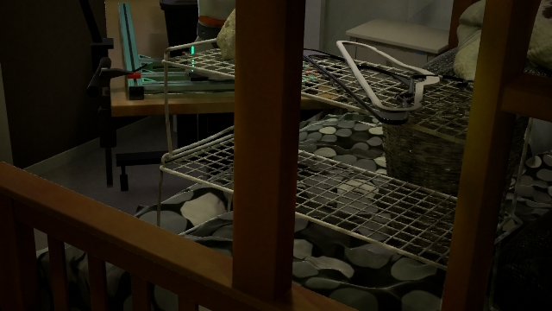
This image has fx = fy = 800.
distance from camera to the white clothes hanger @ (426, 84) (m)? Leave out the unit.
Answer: 1.23
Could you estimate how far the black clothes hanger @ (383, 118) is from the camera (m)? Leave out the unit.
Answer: 1.04
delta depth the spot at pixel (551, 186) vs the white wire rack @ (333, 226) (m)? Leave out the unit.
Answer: 0.56
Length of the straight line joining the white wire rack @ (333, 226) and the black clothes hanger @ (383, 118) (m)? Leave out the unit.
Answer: 0.22
